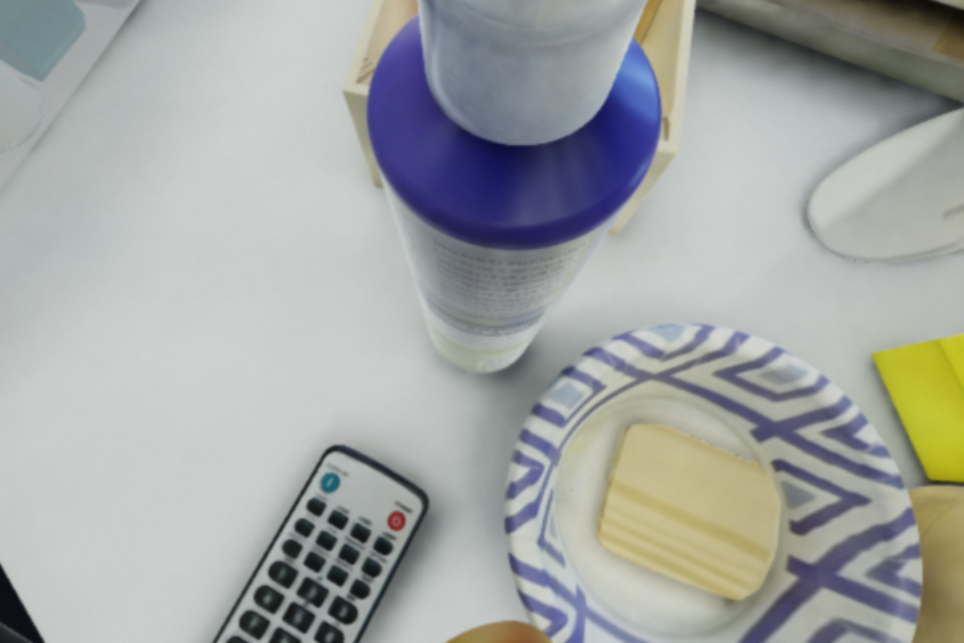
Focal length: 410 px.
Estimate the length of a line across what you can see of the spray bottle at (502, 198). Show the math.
True span ≈ 4.0 cm
Edges: (383, 186), (622, 211)
Span in the image = sqrt((622 - 383)^2 + (211 - 186)^2) = 240 px
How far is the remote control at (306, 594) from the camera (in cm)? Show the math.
True span ≈ 4.9 cm
Edges: (257, 565), (365, 629)
Span in the image = sqrt((365 - 257)^2 + (629 - 565)^2) = 126 px
Distance from the camera = focal length * true span / span in the image = 410 * 4.9 / 126 = 15.9 cm
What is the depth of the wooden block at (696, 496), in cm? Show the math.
True span ≈ 5.8 cm
Edges: (667, 575), (715, 446)
Span in the image = sqrt((715 - 667)^2 + (575 - 446)^2) = 138 px
Distance from the camera = focal length * true span / span in the image = 410 * 5.8 / 138 = 17.2 cm
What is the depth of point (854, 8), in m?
0.192
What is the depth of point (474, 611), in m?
0.174
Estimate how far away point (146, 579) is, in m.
0.176
